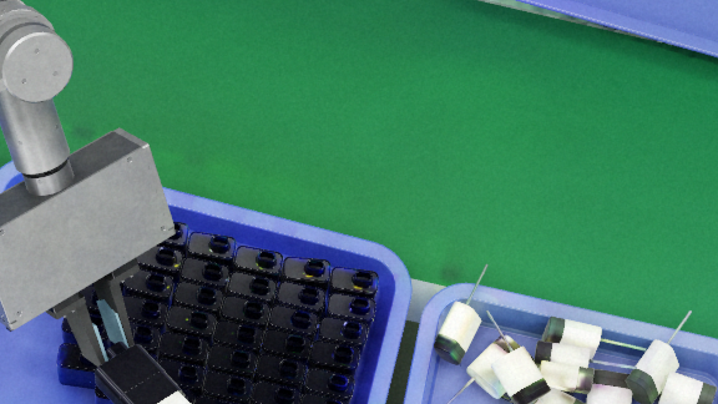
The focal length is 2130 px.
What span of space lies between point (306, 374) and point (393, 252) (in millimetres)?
138

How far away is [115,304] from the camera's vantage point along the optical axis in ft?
5.370

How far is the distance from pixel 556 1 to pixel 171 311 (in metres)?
0.497

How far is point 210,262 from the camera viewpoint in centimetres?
190.4

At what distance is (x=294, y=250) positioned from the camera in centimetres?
197.7

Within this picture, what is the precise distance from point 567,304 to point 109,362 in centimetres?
51.0

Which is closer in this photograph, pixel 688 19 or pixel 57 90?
pixel 57 90

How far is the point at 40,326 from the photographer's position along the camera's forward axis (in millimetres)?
1940

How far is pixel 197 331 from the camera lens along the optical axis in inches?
74.56

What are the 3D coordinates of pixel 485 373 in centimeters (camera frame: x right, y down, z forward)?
(11.5, 15.6, 193.8)

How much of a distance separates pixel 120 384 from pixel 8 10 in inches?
12.41

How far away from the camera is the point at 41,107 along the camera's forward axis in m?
1.532

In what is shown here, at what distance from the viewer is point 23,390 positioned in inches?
75.43

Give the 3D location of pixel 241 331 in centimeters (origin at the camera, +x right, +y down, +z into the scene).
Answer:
(-10.5, 11.5, 189.4)

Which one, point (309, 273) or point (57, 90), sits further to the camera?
point (309, 273)

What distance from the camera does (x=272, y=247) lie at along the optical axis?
1981 mm
